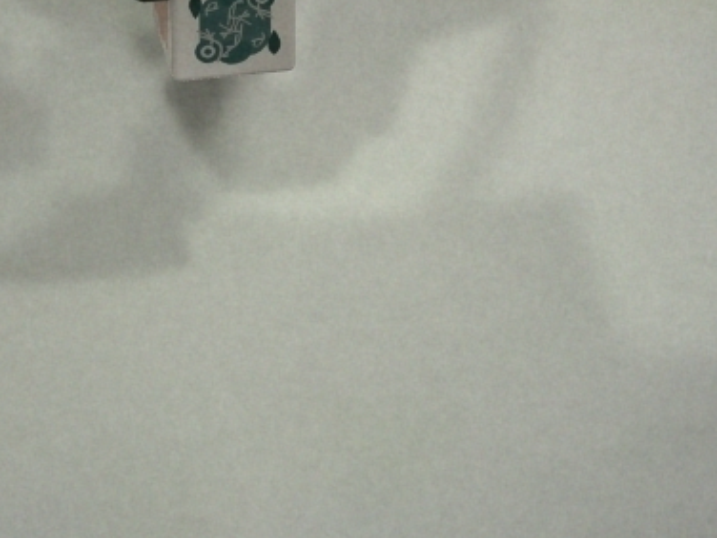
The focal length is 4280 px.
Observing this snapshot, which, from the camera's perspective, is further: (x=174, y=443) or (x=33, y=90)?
(x=33, y=90)

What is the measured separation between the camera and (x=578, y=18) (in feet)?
1.92

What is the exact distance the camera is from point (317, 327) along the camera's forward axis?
53.3 cm

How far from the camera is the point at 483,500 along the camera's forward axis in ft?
1.67

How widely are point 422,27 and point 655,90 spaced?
1.32 inches

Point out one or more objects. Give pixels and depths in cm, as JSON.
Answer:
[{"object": "white die", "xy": [246, 12], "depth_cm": 52.2}]

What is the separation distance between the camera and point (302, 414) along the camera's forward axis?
0.52 meters

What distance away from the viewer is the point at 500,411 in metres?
0.52

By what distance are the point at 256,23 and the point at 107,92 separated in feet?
0.16

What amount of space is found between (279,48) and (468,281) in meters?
0.04

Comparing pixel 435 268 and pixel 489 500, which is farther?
pixel 435 268

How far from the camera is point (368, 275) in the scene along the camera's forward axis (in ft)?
1.77

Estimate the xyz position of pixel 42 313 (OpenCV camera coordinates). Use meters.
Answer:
(-0.039, 0.006, 0.533)

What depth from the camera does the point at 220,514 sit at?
506 mm

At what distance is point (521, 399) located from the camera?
523mm

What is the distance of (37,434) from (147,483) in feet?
0.05

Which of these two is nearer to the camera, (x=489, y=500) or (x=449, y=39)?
(x=489, y=500)

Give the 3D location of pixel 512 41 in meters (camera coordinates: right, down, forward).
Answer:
(0.021, -0.031, 0.580)
